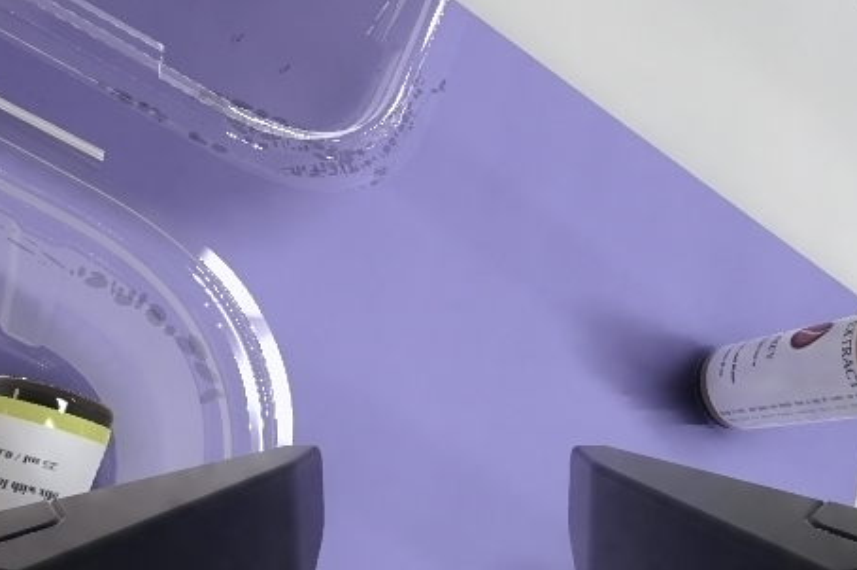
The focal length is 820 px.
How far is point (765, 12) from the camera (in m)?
0.296
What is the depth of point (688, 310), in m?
0.241
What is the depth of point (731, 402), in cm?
21.9
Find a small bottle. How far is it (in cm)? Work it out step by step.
Position in the image: (750, 382)
Opposite edges: (799, 328), (820, 420)
Size in the image = sqrt((820 - 799)**2 + (420 - 328)**2) = 94 px
Real size ~ 2.3 cm
Distance = focal length * real size / size in the image = 820 * 2.3 / 94 = 20.1 cm
